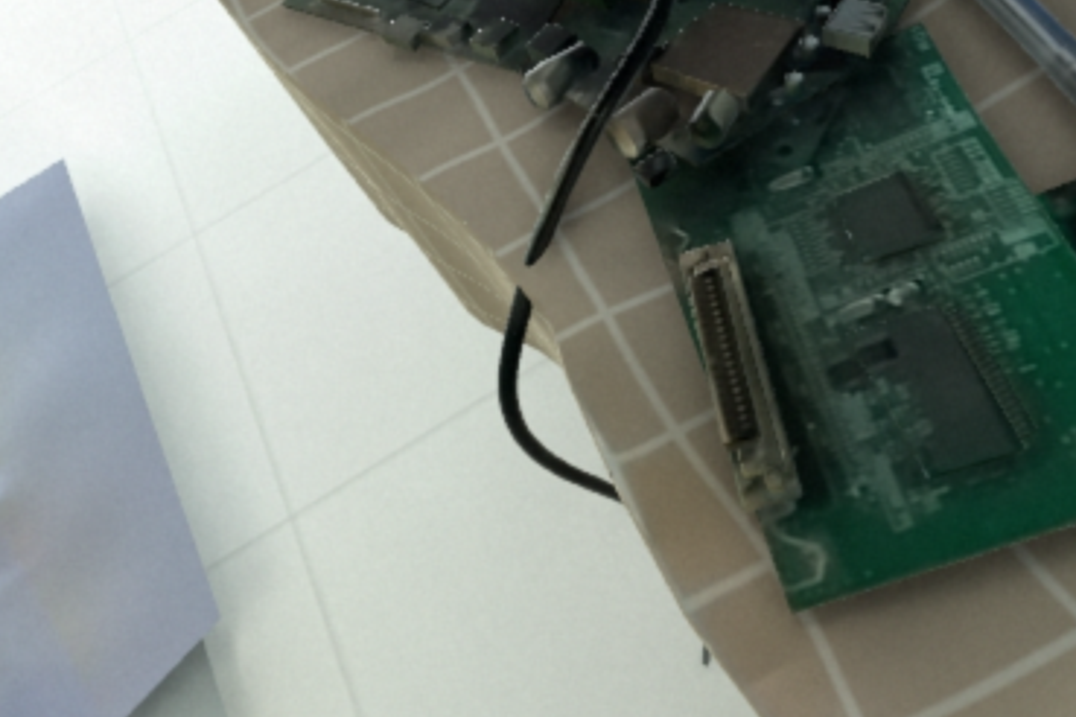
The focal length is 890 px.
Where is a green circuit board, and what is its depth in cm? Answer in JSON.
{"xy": [914, 240], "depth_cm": 23.7}
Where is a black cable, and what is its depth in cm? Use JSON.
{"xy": [561, 187], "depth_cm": 27.1}
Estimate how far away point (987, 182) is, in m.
0.242
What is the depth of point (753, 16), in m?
0.280
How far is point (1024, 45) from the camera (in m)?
0.257
